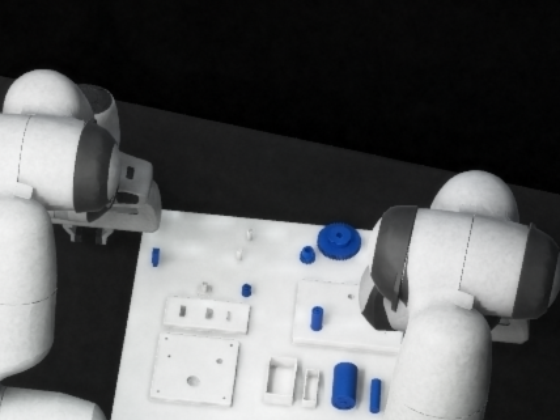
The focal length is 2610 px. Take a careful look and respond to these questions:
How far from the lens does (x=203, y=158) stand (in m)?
3.83

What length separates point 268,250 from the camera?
12.187 feet

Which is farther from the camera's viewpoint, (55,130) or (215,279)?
(215,279)

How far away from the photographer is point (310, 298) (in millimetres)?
3644

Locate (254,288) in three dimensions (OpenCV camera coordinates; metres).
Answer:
(-0.036, 0.110, 3.670)

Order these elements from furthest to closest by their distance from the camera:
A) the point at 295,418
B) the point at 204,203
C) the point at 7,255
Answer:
the point at 204,203, the point at 295,418, the point at 7,255

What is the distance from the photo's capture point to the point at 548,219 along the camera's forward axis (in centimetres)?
378.2

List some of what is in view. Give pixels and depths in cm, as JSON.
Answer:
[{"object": "thick blue cylinder", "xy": [342, 370], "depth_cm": 354.3}]

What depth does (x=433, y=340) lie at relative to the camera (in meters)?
2.86

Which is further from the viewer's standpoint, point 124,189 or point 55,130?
point 124,189

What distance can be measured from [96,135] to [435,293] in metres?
0.44

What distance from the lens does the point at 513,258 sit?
2895mm

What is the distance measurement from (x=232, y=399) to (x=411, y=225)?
711mm

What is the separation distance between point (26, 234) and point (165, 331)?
68.7 centimetres

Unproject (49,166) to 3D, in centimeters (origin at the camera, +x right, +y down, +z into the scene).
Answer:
(-26.5, -5.0, 299.6)

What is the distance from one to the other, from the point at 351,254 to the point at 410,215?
2.588ft

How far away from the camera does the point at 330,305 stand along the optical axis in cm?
363.8

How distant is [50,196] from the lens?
3.01m
